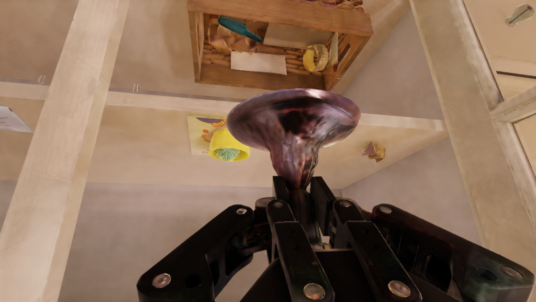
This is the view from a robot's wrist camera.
> I'd like to know the vertical offset, gripper frame, from my fingers' line to the index card at (261, 65). (Unit: inches) Roughly is fine.
Target offset 4 in up.
> Compute the distance along the gripper's forward axis from the finger tips to the index card at (261, 65). (Unit: inches) Roughly is fine.
17 in more.
> my fingertips and the teal utensil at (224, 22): how far apart in inches? Roughly is fine.
About 17 in straight-line.
